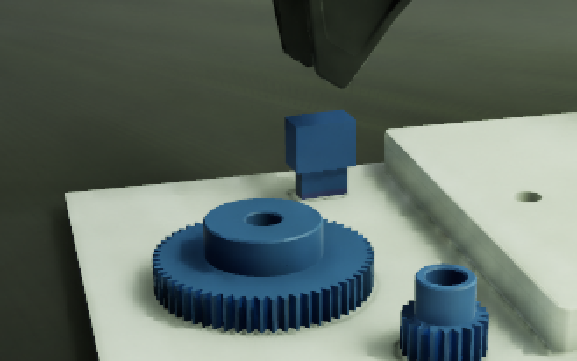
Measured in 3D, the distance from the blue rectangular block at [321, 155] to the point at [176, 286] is 96 mm.
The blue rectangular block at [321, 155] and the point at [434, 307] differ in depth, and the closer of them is the point at [434, 307].
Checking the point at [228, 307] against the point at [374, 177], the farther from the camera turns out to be the point at [374, 177].
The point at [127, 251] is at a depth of 386 mm.
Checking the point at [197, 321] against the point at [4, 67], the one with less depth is the point at [197, 321].
